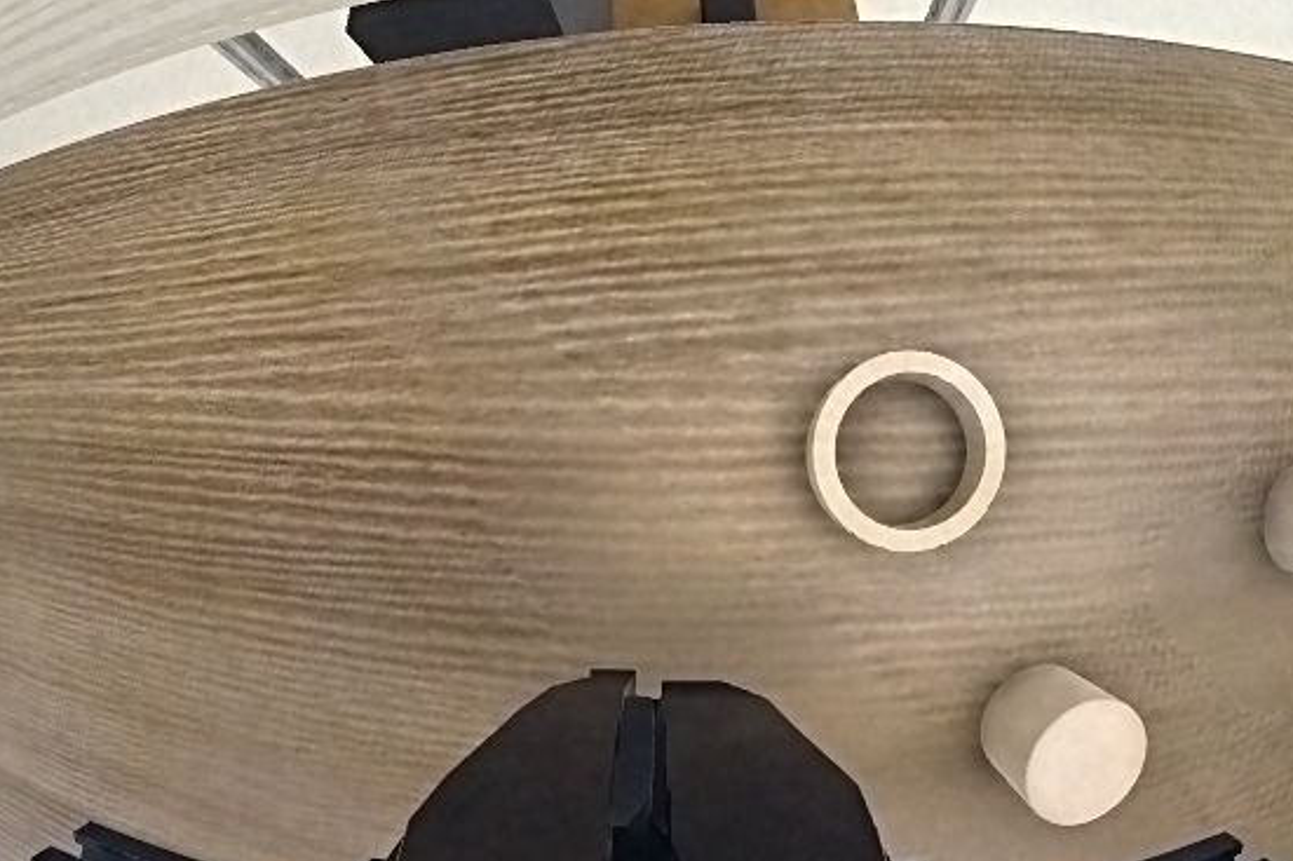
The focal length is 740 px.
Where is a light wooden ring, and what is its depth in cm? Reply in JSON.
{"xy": [970, 414], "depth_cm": 14.8}
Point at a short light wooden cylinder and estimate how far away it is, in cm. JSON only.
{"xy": [1073, 758], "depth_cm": 11.6}
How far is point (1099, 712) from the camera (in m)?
0.12
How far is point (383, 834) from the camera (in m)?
0.15
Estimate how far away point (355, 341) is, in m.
0.17
